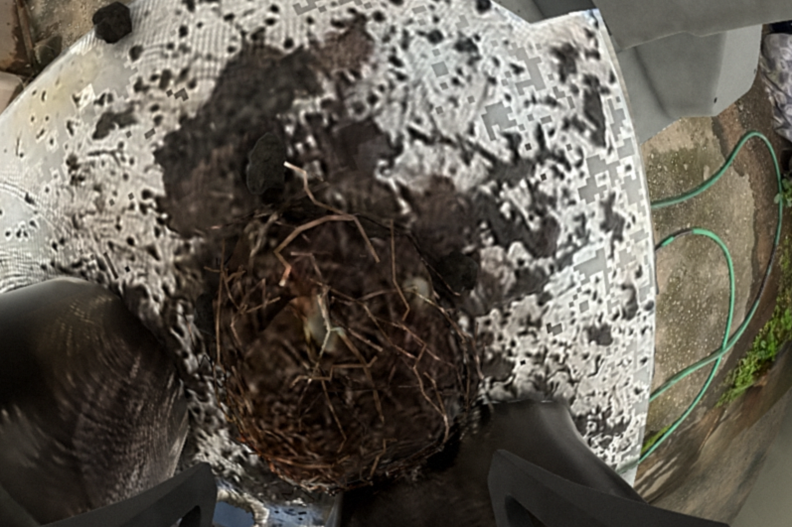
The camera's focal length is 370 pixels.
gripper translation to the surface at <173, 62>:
Left by 3.4 in / up by 6.0 in / forward by 3.1 in.
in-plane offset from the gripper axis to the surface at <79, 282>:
Left by 6.0 in / up by 1.7 in.
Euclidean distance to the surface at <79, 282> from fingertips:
7.0 in.
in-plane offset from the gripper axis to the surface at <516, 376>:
Right by 3.7 in / down by 0.6 in.
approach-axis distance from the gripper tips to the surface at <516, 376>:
3.6 in.
